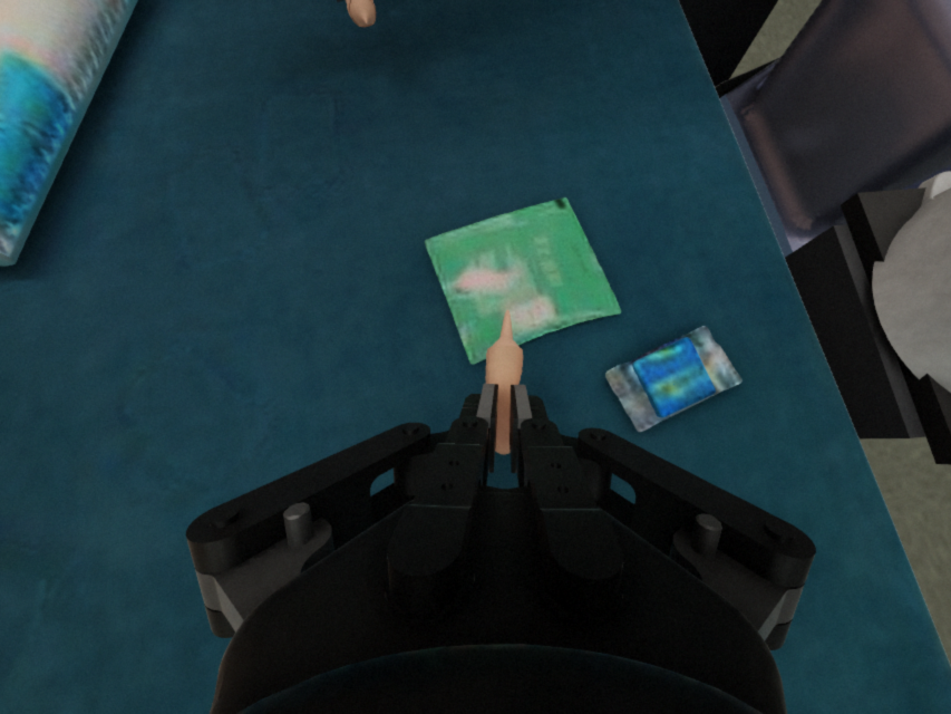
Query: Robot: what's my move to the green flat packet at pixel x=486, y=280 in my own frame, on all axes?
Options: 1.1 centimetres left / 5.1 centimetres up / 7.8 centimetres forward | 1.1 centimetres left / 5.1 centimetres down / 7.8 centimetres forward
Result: 1.1 centimetres left / 5.1 centimetres up / 7.8 centimetres forward
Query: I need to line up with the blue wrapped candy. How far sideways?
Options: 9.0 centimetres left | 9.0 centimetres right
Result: 9.0 centimetres right
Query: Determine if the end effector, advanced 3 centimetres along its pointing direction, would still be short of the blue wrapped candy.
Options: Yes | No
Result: Yes
